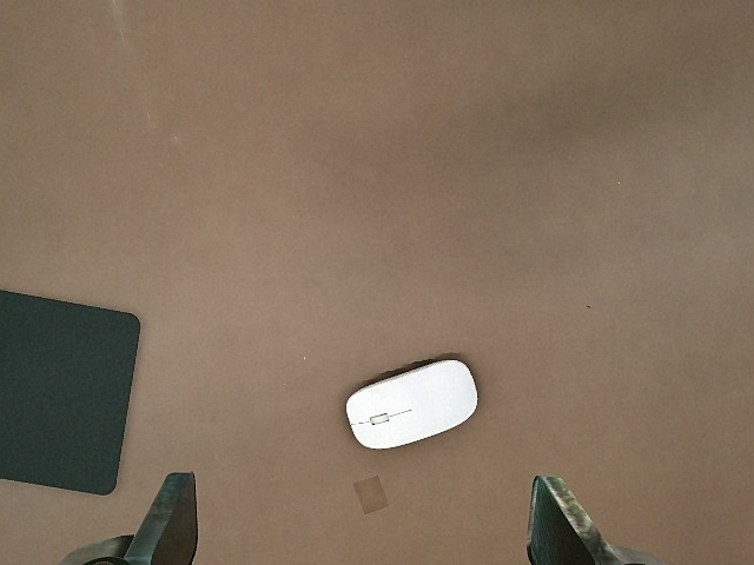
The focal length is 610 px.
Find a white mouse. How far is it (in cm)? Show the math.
Location: (392, 409)
Edges: (351, 426), (474, 385)
Apparent size = √((474 - 351)² + (426 - 385)²) = 130 px
True size ≈ 11.2 cm
Depth = focal length × true size / apparent size = 610 × 11.2 / 130 = 52.6 cm
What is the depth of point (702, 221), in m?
0.532
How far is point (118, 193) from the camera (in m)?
0.516
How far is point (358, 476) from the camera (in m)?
0.547
